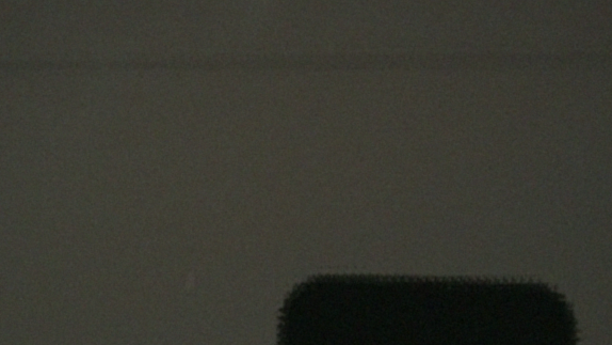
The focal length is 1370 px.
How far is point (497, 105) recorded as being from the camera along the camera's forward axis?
9.8 centimetres

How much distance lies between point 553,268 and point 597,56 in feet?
0.051

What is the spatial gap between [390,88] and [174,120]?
16 millimetres

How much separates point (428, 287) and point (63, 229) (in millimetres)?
26

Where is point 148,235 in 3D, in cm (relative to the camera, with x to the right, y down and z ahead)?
(-1.1, 0.4, 9.7)

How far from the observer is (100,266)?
0.097 meters

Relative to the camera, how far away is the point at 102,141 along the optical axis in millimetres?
98

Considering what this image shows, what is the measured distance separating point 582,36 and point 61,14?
3.7 cm

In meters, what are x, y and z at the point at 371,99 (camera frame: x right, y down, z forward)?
(0.005, -0.005, 0.098)

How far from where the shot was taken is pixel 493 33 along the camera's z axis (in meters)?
0.099

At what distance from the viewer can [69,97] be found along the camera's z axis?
0.099 meters

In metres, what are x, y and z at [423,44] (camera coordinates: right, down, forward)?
(0.008, -0.009, 0.099)

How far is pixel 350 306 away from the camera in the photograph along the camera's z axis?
95 millimetres

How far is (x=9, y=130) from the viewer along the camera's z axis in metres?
0.098

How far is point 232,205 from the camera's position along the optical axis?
0.097 meters

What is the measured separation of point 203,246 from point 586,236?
0.027 metres

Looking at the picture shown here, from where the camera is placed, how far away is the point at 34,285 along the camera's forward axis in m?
0.096
